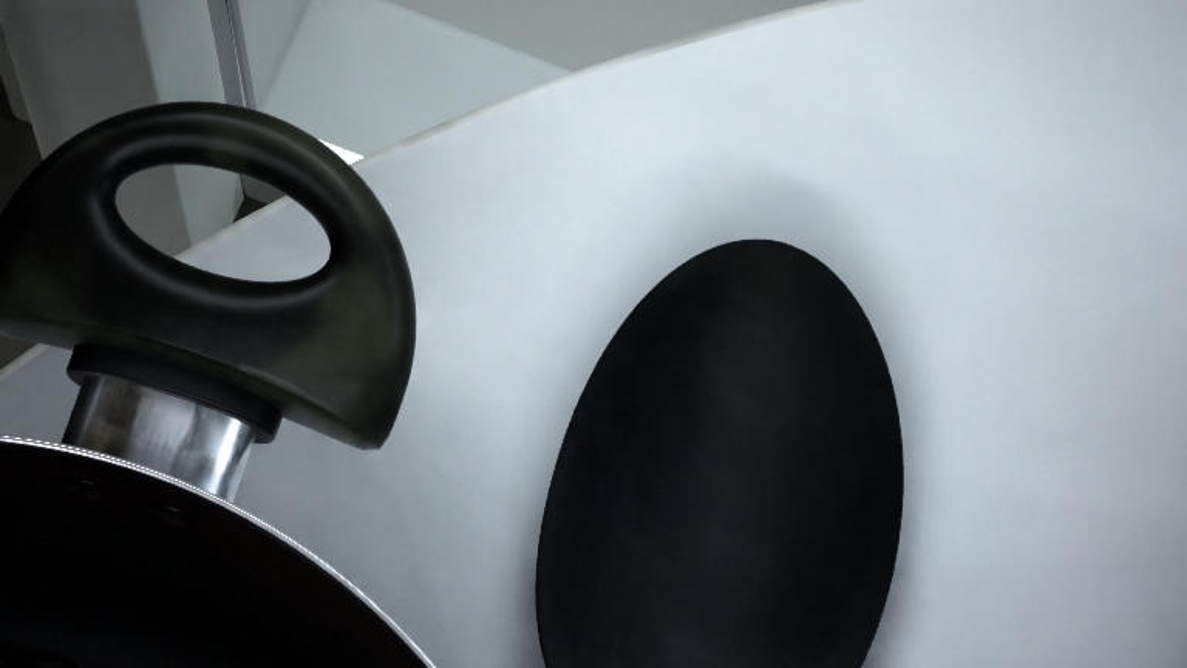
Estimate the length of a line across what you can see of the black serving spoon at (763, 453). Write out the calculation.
Actual size ≈ 7.0 cm
Endpoints: (558, 453), (902, 453)
Size in pixels = 902 − 558 = 344 px
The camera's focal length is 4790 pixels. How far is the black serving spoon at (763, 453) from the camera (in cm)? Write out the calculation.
Distance from the camera = focal length × actual size ÷ size in pixels = 4790 × 7.0 ÷ 344 = 97.5 cm
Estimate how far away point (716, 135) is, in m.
1.014
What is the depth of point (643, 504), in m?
0.977
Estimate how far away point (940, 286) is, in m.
1.004
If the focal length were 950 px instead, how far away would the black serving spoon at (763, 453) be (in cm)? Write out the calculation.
Distance from the camera = focal length × actual size ÷ size in pixels = 950 × 7.0 ÷ 344 = 19.3 cm
